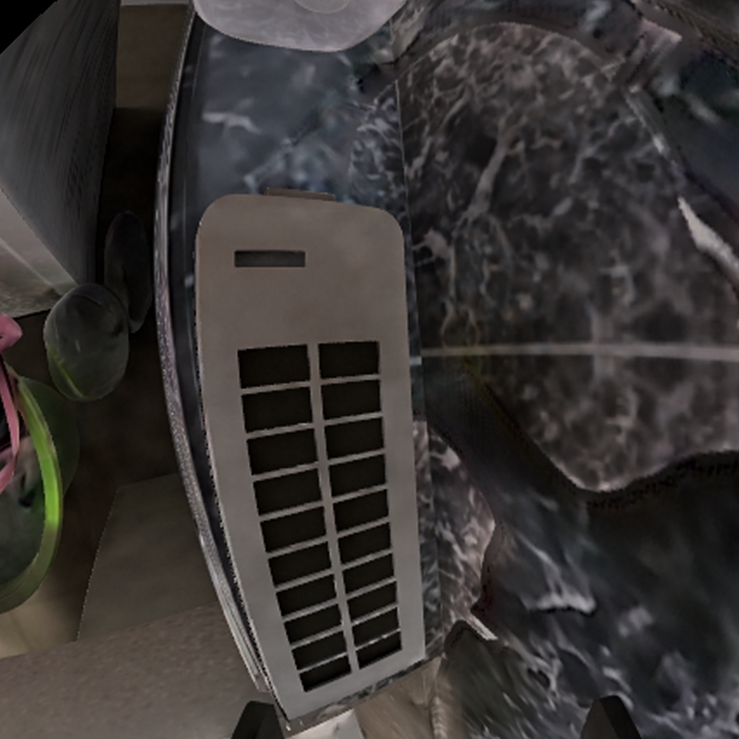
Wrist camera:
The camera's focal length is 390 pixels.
How far into the scene is the slatted rectangular box at pixel (323, 588), counting from the camera? 164 mm
Using depth, how far is the slatted rectangular box at pixel (323, 588) from the spot at (608, 727)? 139 mm
Is the spot at (394, 725) in front of the spot at (269, 241), as seen from the camera? No
In this picture, how far from the camera is the spot at (608, 727)? 52 mm
depth from camera for the spot at (389, 498) 181 mm
Give the depth of the spot at (302, 356) relative to the camera. 163 mm
